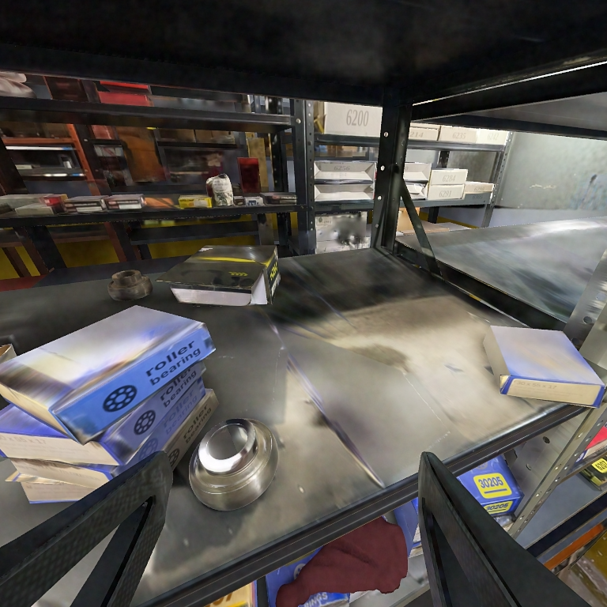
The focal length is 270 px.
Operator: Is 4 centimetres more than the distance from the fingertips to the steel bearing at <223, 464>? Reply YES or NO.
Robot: NO.
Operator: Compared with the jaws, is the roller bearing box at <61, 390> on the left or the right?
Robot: Left.
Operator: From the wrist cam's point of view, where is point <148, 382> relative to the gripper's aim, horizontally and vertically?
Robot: Left: 7.7 centimetres, up: 0.1 centimetres.
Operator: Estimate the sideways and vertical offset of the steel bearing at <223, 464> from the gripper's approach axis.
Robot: Left: 4.3 centimetres, down: 4.2 centimetres.
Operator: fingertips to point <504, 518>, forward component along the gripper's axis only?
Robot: Approx. 15.6 centimetres.
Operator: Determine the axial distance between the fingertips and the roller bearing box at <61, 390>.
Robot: Approx. 2.7 centimetres.
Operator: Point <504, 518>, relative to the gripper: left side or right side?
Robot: Right.
